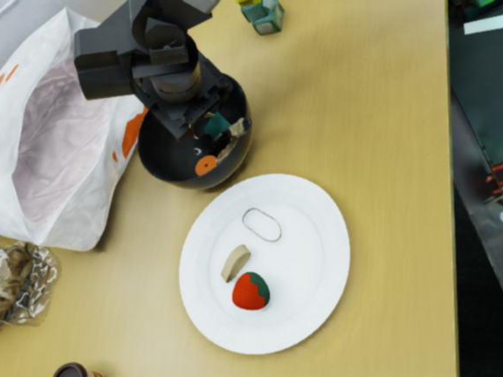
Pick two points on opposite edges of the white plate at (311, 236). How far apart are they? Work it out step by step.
Physical span ≈ 22.5 cm
Edges: (264, 174), (264, 353)
Span in the image = 353 - 174 = 179 px
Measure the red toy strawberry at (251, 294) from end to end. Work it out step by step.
Physical span ≈ 4.4 cm
Edges: (251, 271), (251, 310)
Span in the image = 310 - 271 = 39 px
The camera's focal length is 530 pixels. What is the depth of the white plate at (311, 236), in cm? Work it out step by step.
Depth = focal length × physical span / span in the image = 530 × 22.5 / 179 = 66.6 cm
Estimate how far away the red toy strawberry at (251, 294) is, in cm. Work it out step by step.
Depth = focal length × physical span / span in the image = 530 × 4.4 / 39 = 59.8 cm
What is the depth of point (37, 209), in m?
0.801
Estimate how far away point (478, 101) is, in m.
0.755
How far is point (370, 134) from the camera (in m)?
0.668
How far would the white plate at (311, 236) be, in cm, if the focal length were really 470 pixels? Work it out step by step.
Depth = focal length × physical span / span in the image = 470 × 22.5 / 179 = 59.1 cm
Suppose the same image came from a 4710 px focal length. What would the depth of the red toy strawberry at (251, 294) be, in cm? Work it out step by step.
Depth = focal length × physical span / span in the image = 4710 × 4.4 / 39 = 531.4 cm
